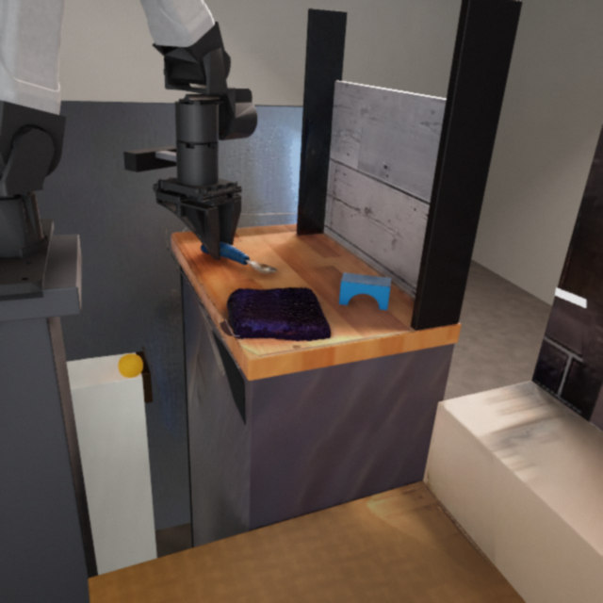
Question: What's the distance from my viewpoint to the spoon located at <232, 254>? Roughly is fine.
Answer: 75 cm

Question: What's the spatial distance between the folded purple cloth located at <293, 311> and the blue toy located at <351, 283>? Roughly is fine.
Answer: 8 cm

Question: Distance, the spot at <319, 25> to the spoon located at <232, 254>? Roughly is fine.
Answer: 35 cm

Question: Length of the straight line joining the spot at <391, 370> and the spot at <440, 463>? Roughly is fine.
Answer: 15 cm

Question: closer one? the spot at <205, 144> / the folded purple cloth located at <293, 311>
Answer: the folded purple cloth located at <293, 311>

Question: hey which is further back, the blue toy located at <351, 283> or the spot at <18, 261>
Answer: the blue toy located at <351, 283>

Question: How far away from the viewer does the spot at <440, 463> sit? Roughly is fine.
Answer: 68 cm

